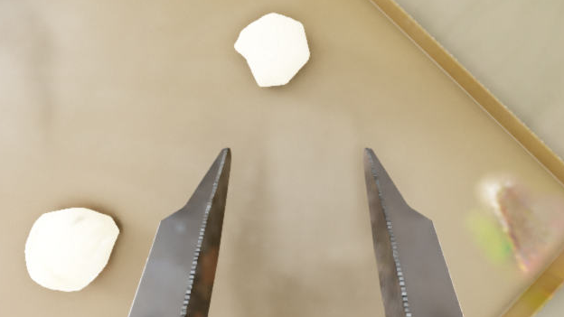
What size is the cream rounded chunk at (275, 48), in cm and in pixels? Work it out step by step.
True size ≈ 3.6 cm
Opposite edges: (257, 19), (293, 75)
Apparent size = sqrt((293 - 257)^2 + (75 - 19)^2) = 67 px
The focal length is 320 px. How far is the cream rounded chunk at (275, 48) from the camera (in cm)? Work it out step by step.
Distance from the camera = focal length * true size / apparent size = 320 * 3.6 / 67 = 17.2 cm
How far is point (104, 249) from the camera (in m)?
0.167
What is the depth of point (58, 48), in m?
0.194
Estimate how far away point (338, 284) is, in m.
0.175
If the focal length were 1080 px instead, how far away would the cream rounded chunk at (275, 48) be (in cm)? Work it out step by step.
Distance from the camera = focal length * true size / apparent size = 1080 * 3.6 / 67 = 58.0 cm
